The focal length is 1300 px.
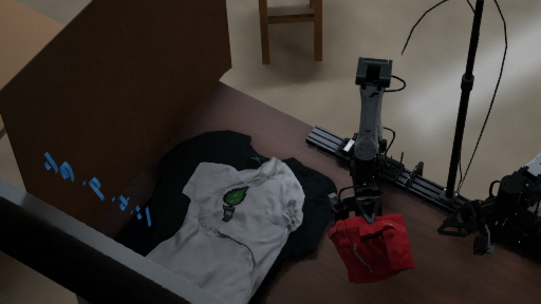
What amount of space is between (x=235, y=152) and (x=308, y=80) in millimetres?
1178

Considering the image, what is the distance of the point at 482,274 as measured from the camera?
11.744 ft

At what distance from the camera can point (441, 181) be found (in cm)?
464.6

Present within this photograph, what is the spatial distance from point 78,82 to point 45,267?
18.52 inches

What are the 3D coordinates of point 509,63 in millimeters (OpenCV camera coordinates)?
(907, -334, 4943)

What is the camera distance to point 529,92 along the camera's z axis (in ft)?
15.950

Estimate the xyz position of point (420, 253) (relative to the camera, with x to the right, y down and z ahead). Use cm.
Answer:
(41.5, 28.3, 362.5)

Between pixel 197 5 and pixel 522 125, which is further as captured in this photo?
pixel 522 125

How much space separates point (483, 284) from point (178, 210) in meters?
0.873

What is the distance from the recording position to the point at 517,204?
10.680ft

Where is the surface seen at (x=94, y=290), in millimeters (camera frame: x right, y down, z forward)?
(-424, 335, 3146)

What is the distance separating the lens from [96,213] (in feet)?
12.142

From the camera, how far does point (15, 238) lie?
324.1 centimetres

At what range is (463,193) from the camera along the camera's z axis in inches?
181.55

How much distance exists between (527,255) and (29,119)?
1420 millimetres

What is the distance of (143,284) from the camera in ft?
10.340

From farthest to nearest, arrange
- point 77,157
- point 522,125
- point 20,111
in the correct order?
point 522,125
point 77,157
point 20,111

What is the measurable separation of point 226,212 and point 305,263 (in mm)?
266

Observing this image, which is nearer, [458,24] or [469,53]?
[469,53]

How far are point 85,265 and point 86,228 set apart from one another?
107 mm

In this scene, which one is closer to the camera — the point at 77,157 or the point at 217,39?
the point at 77,157

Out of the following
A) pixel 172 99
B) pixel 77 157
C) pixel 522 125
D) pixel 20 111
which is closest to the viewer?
pixel 20 111

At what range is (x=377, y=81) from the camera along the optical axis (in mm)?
3443
